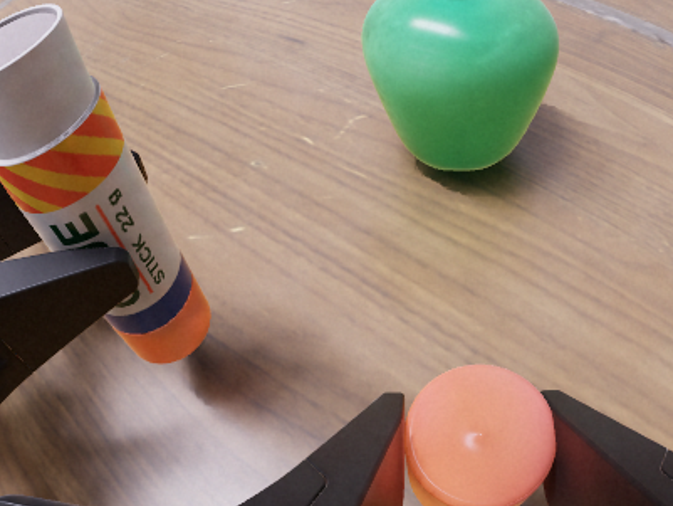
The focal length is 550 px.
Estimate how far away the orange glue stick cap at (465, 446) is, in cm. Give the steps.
Physical span: about 2.6 cm
Edge pixels: (404, 446), (555, 446)
Apparent span = 555 - 404 = 151 px
Distance from the camera = focal length * physical span / apparent span = 550 * 2.6 / 151 = 9.5 cm
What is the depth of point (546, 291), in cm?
18.4
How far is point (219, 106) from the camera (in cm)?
24.7
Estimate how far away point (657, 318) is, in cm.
17.7
